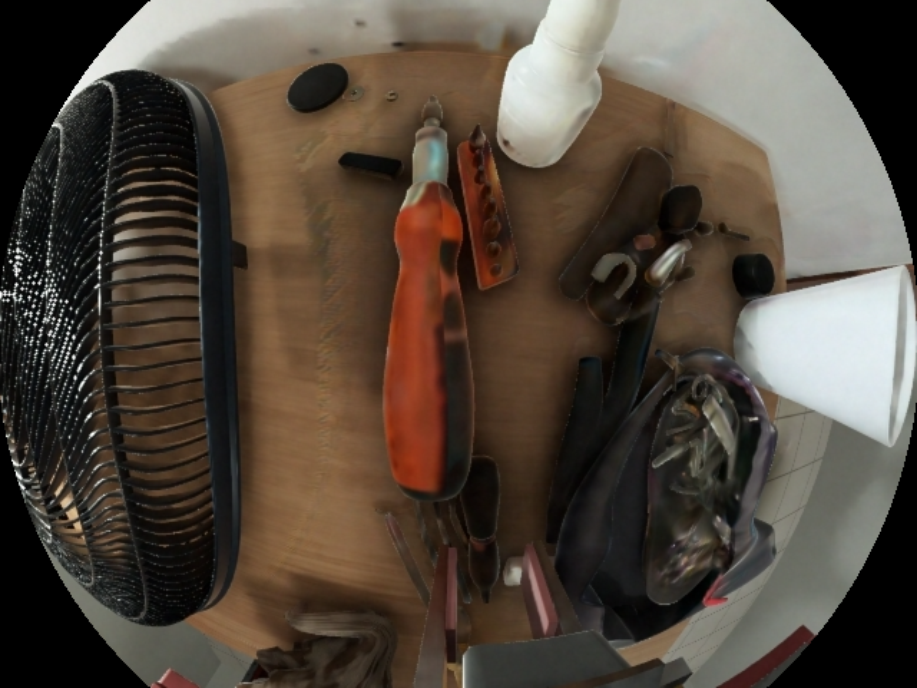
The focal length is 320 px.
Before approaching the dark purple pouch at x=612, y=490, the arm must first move 5.8cm to the right and 2.2cm up.
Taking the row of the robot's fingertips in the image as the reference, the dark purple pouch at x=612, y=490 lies above it.
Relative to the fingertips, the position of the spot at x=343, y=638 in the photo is lower.
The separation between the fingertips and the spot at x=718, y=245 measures 21.1cm.
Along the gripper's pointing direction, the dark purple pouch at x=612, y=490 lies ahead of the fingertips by 1.8cm.
